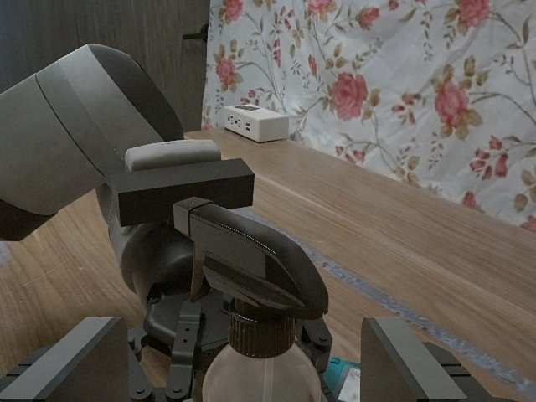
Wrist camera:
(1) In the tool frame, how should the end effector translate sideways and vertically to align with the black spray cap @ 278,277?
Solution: 0.4 in to the right / 0.5 in down
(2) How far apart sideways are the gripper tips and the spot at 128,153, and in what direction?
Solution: 3.5 in to the left
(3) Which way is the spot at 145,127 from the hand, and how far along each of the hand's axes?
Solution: 3.4 in to the left / 2.3 in up / 11.9 in forward
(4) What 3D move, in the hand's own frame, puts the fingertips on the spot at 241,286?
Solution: 0.3 in to the left / 0.7 in down / 5.3 in forward
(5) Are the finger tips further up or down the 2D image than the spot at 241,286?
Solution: down
